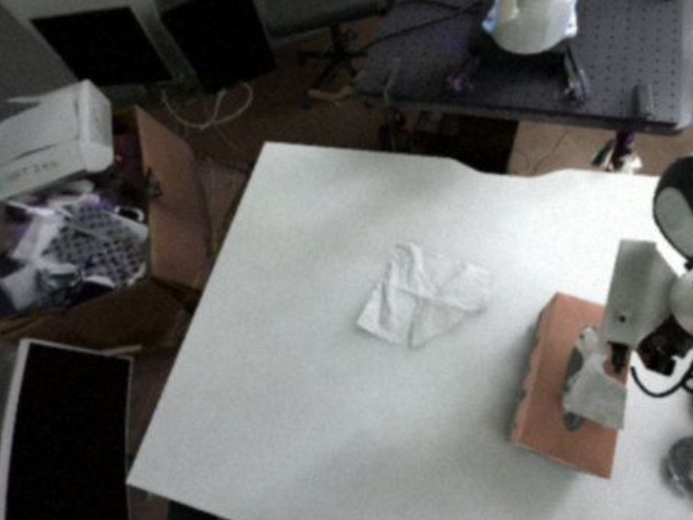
Input: What is the distance between pixel <561, 108> and the white tissue @ <405, 298>, measured point to point in centimetres?
Output: 49.8 centimetres
Input: Taking depth into account, what's the distance between the pink tissue box @ <595, 453> and pixel <655, 255> in centimetres?
Output: 27.3 centimetres
Input: Can you see whether the pink tissue box @ <595, 453> or the white tissue @ <405, 298> is farther from the camera?
Output: the white tissue
